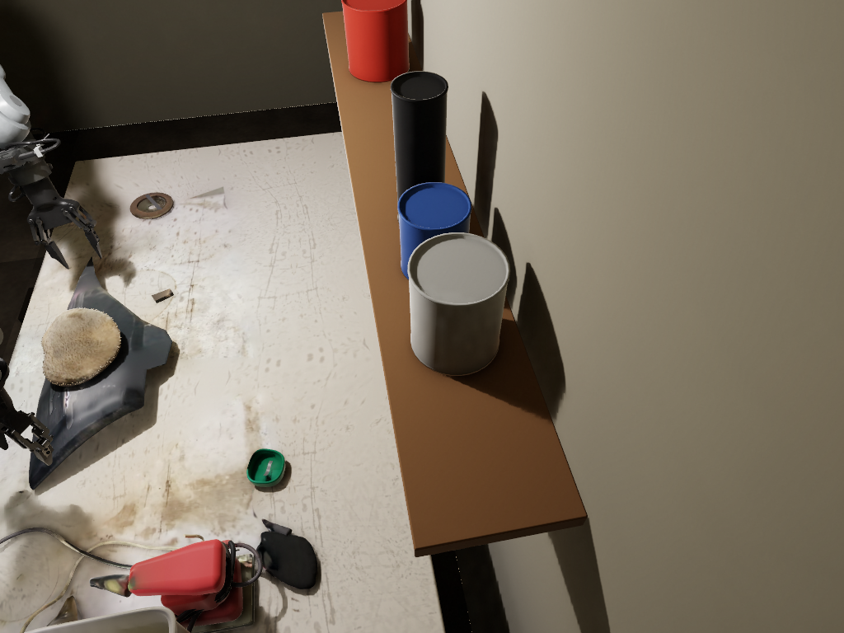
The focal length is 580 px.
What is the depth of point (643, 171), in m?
0.345
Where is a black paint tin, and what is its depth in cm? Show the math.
Pixel: (421, 132)
Edge pixels: (394, 139), (445, 136)
Apparent size = √((445 − 394)² + (139 − 136)²) = 51 px
Actual size ≈ 6.0 cm
Distance from the camera = focal length × actual size ÷ apparent size = 580 × 6.0 ÷ 51 = 68.2 cm
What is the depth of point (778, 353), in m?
0.255
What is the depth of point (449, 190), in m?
0.680
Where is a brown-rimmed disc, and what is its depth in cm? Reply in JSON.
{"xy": [143, 213], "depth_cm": 143.2}
